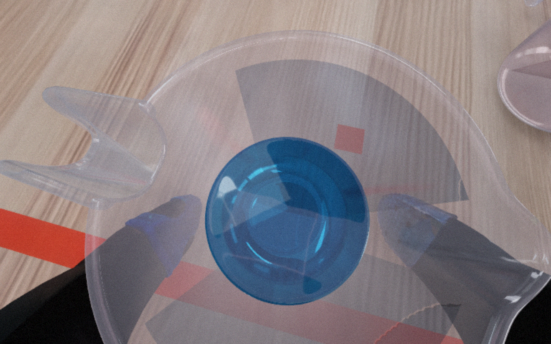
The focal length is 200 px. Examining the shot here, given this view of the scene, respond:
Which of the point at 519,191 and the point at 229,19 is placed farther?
the point at 229,19

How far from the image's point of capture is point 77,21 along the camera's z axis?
6.77 inches

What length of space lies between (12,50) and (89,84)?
0.077 metres

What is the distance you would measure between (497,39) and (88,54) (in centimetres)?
34.0

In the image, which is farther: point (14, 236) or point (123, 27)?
point (123, 27)

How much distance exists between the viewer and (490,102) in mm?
153

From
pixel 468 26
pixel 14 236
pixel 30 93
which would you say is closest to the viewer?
pixel 14 236

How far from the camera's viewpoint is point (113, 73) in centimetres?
15.8

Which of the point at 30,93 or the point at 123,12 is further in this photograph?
the point at 123,12

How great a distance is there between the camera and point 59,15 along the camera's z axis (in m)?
0.174

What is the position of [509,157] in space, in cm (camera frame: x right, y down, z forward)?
(16.5, -1.0, 14.2)

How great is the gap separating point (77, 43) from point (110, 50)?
0.029 m

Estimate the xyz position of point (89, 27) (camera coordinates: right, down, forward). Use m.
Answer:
(-0.158, -0.122, 0.170)

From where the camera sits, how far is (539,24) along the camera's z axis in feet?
0.574

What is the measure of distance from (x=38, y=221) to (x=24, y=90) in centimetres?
10.5

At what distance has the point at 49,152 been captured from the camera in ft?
0.459

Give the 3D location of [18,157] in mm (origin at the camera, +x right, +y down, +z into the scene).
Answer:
(-178, -10, 139)

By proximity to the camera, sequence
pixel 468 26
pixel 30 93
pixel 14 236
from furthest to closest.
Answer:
pixel 468 26, pixel 30 93, pixel 14 236

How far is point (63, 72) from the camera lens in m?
0.158

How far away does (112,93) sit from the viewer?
0.153 metres

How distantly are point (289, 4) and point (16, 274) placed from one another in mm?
274

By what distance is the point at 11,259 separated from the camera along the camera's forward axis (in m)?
0.121

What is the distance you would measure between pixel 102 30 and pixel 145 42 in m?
0.040
